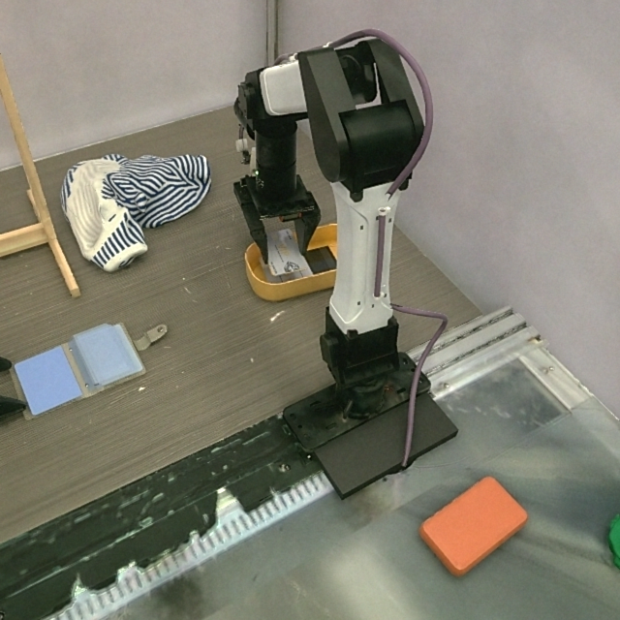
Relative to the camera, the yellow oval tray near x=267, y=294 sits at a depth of 101.3 centimeters.
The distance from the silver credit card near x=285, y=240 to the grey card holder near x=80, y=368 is 35.3 centimeters.
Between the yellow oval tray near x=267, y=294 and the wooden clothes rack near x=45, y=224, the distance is 37.0 centimeters.
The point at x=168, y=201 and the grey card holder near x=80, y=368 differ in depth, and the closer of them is the grey card holder near x=80, y=368.
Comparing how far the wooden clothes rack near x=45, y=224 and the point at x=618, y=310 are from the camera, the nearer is the point at x=618, y=310.
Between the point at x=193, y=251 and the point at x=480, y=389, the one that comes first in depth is the point at x=480, y=389.
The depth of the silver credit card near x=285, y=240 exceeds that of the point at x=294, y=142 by 14.3 centimeters.
